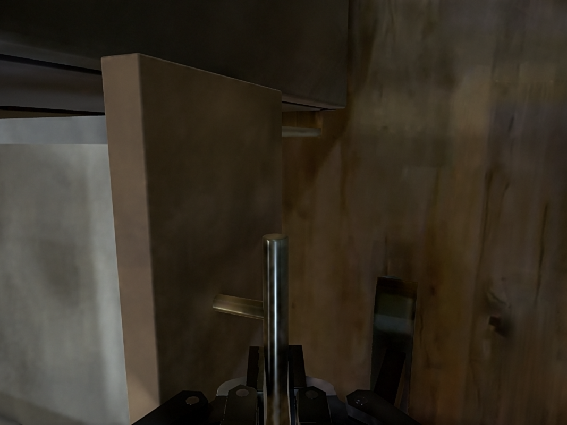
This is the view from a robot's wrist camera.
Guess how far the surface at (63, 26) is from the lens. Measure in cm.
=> 22.6 centimeters.
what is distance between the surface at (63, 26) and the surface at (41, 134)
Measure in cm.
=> 8.0 centimeters.
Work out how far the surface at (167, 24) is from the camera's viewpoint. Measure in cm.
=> 30.9 centimeters.
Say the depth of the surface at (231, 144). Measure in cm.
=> 20.6 centimeters.
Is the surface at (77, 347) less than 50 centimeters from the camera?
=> Yes.
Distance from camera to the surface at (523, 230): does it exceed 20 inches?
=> Yes.
